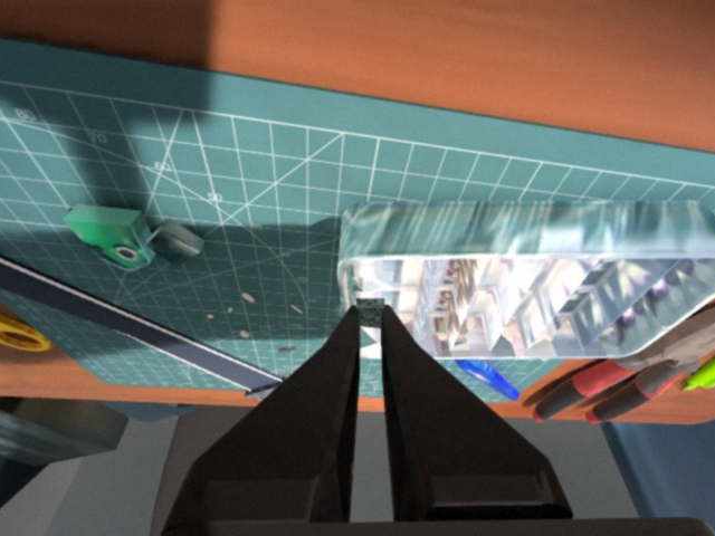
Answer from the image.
Weighing the clear parts box seen at column 617, row 269 against the point at column 469, row 146 for camera distance, the nearer is the point at column 469, row 146.
The range from the camera to the blue handled cutters seen at column 488, row 377 is 18.9 centimetres.
The z-distance from the camera to the point at column 161, row 350 is 19.0 centimetres.
The camera sees the point at column 622, row 344 at a depth of 13.9 centimetres.
The distance between the lens and the point at column 50, row 424 is 63.4 centimetres.
